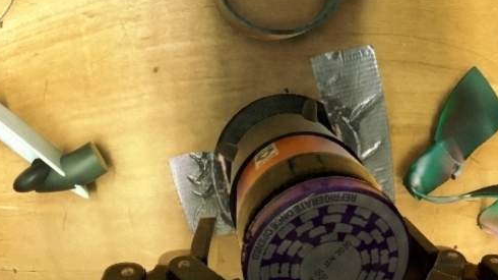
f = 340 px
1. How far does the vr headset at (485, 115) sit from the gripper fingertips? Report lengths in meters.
0.19m
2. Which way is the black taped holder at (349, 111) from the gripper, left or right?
Right
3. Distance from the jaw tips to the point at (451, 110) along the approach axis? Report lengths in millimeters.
74mm
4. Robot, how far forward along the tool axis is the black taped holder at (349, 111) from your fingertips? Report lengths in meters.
0.09m
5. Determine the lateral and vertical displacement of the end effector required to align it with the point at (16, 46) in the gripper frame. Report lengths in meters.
Left: 0.21m and up: 0.11m
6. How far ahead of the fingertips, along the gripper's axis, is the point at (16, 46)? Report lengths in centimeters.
9cm
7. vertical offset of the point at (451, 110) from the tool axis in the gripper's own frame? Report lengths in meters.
Up: 0.06m
